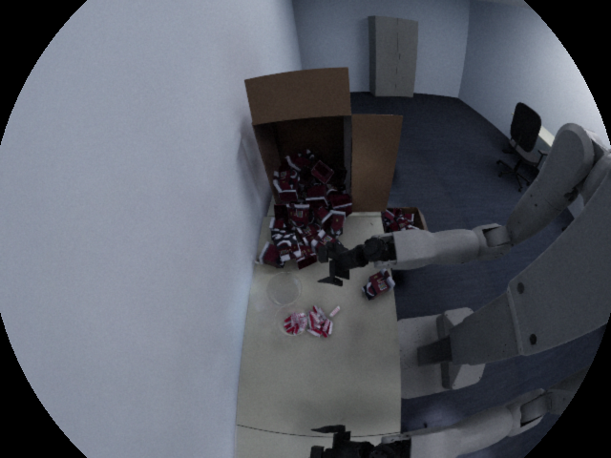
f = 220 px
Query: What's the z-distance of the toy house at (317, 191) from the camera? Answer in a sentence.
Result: I'd say 39.0 inches.
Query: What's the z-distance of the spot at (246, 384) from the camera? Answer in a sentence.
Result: I'd say 25.9 inches.
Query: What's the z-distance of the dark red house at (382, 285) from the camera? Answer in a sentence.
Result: I'd say 31.0 inches.
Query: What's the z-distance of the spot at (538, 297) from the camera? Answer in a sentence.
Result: I'd say 9.2 inches.
